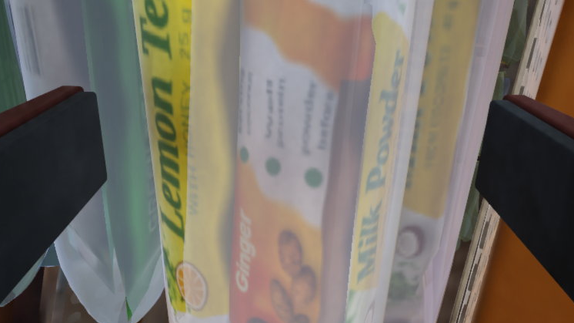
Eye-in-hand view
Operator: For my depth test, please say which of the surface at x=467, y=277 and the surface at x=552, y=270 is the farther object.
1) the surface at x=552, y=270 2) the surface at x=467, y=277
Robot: 2
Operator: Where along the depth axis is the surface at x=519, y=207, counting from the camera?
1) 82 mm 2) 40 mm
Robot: 1
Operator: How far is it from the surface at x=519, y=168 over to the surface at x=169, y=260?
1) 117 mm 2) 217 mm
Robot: 1
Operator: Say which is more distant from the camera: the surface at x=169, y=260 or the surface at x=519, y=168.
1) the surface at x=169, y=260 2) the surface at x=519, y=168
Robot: 1
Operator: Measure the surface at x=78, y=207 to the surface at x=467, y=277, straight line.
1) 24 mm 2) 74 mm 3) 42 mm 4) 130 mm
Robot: 4
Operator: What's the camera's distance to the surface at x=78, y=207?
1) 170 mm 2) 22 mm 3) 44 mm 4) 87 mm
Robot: 4
